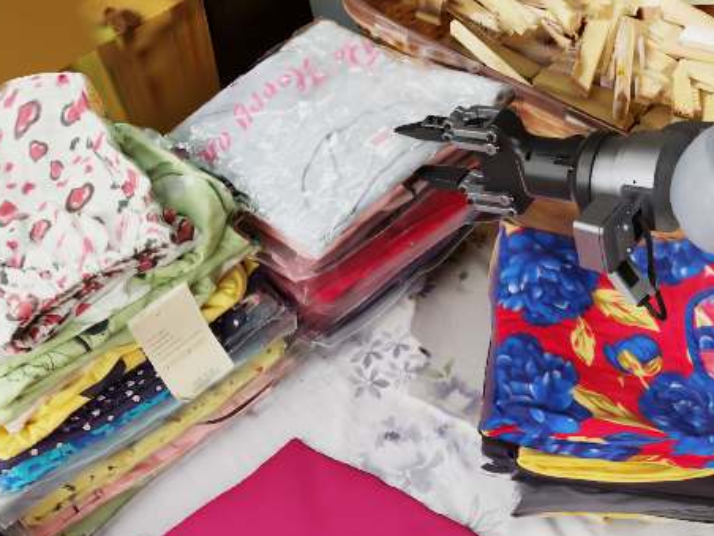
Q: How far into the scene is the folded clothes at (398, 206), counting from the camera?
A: Approximately 837 mm.
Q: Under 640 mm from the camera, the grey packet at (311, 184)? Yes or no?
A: No.
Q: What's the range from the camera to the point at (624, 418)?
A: Approximately 701 mm.
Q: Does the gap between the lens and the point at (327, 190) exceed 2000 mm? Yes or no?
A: No.
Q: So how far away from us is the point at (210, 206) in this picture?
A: Approximately 783 mm.
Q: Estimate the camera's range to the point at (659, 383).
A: Approximately 734 mm.
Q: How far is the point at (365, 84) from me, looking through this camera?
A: Approximately 876 mm.
